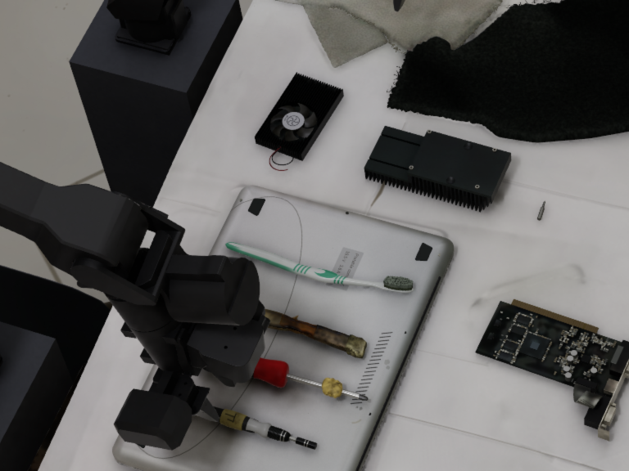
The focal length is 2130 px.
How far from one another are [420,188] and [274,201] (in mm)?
147

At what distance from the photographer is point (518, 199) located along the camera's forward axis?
7.029 ft

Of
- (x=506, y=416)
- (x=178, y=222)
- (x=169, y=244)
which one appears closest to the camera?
(x=169, y=244)

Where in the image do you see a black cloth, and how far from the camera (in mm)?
(548, 98), 2196 mm

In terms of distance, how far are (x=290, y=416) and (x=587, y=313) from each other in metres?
0.306

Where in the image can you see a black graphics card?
(570, 351)

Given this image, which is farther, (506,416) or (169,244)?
(506,416)

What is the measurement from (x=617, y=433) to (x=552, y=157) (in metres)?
0.324

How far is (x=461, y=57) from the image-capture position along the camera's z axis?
7.342 ft

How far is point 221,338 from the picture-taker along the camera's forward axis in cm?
184.3

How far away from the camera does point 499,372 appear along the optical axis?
2.034 meters

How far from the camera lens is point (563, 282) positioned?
2.083 metres

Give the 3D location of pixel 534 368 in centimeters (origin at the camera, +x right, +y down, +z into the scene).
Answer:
(20.9, 12.7, 202.7)

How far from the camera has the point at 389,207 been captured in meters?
2.154

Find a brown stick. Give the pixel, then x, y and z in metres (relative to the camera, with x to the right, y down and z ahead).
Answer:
(321, 332), at (0.007, 0.093, 2.045)

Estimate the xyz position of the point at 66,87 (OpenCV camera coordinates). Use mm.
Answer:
(-384, -229, 3313)

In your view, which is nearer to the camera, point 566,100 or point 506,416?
point 506,416

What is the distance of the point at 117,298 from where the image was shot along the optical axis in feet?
5.919

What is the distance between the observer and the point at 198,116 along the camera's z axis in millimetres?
2243

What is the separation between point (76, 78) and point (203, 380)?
17.69 inches

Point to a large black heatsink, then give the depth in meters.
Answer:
[469, 178], 2.120 meters
